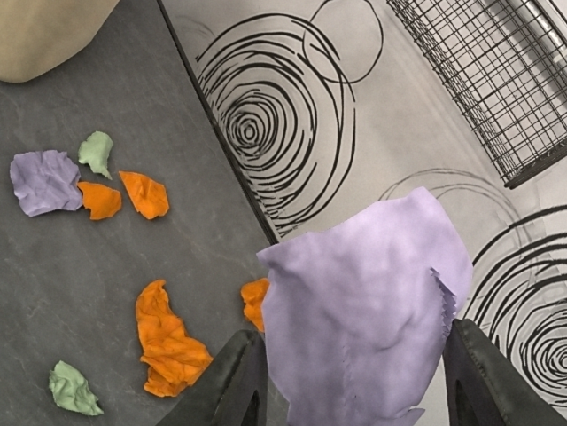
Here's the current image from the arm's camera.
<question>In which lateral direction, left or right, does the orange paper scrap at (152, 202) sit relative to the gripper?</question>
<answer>left</answer>
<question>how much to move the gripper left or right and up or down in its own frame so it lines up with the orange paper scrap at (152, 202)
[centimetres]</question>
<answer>left: 19.3 centimetres and down: 14.0 centimetres</answer>
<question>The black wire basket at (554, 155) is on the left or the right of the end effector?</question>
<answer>right</answer>
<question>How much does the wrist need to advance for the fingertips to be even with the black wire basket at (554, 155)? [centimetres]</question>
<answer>about 15.1 centimetres</answer>
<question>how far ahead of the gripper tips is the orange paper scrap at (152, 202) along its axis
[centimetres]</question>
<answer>about 26.5 centimetres</answer>
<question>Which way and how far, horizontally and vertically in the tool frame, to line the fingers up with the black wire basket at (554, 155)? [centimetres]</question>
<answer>right: 12.7 centimetres and down: 2.6 centimetres</answer>
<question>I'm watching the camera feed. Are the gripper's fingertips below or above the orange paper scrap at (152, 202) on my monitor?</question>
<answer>below</answer>
